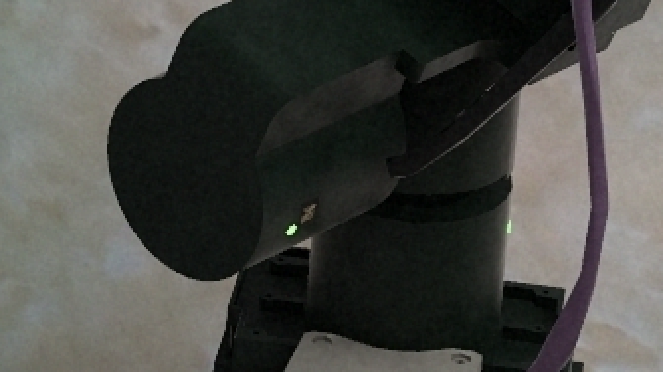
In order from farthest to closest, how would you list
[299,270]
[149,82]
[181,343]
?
[181,343] > [299,270] > [149,82]

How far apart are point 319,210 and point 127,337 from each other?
268 mm

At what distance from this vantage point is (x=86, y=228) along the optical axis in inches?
48.89

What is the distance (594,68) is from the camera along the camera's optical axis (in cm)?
91.2

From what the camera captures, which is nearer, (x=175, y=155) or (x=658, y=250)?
(x=175, y=155)

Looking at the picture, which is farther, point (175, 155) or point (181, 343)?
point (181, 343)

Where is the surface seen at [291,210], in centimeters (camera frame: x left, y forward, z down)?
(1.0, 95.3, 0.6)

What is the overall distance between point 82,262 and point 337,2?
293 millimetres

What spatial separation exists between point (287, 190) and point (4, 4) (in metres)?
0.362

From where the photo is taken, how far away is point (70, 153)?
4.125 feet

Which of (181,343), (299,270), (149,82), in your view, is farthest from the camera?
(181,343)

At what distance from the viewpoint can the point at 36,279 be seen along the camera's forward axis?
48.48 inches

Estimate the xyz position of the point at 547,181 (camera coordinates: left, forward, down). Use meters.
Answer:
(-0.074, 1.252, -0.002)

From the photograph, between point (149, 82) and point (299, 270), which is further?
point (299, 270)

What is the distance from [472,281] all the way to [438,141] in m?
0.081

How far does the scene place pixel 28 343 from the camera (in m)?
1.219

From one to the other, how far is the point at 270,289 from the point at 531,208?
18.9 cm

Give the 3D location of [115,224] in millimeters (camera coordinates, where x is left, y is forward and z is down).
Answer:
(74, 1243, 13)

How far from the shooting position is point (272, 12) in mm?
953

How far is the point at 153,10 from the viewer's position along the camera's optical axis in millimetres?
1288

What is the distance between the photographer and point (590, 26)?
91.1 centimetres

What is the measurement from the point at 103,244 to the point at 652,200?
0.619ft

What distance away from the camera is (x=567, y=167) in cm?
125.5
